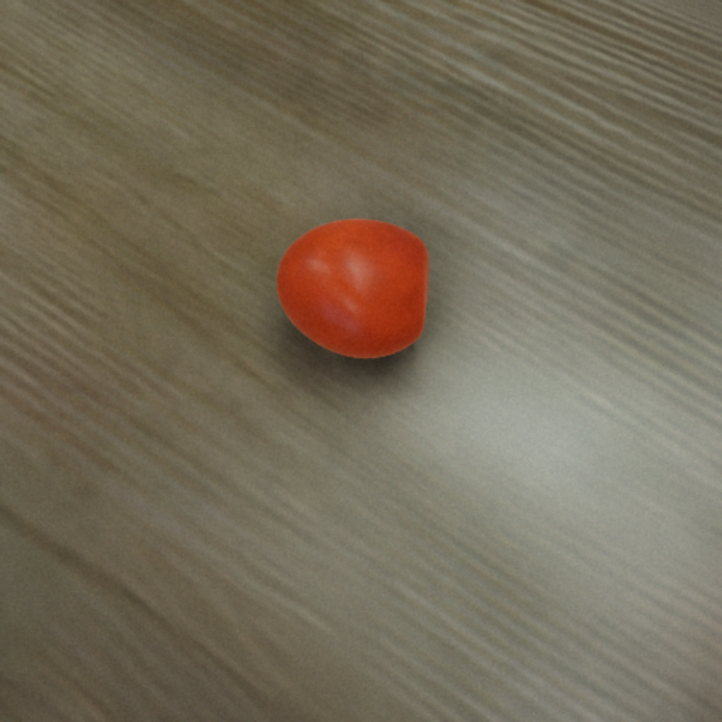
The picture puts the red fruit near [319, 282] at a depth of 7.6 in.
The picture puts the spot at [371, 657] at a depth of 7.6 in.
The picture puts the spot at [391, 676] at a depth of 7.5 in.
